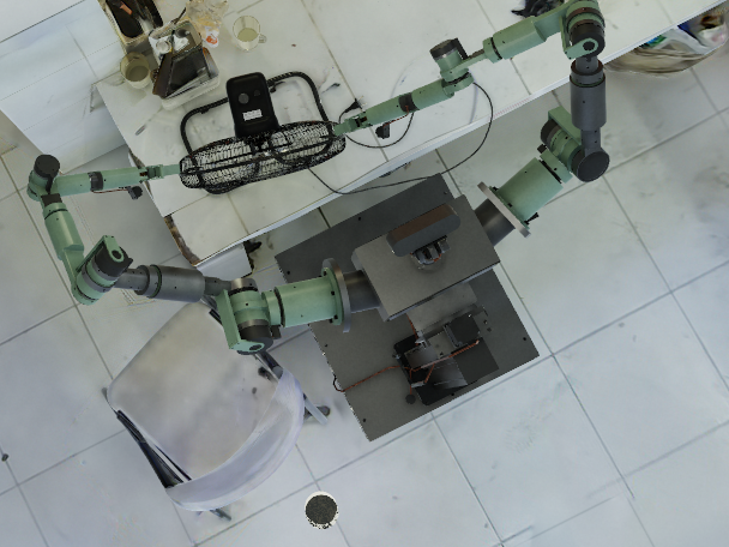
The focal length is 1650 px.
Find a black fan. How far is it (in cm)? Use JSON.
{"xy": [260, 126], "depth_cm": 390.2}
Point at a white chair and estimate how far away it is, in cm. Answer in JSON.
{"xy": [172, 386], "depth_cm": 457.8}
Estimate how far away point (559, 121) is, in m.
3.654
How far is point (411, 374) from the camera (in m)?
4.572
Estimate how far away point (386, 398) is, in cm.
458.0
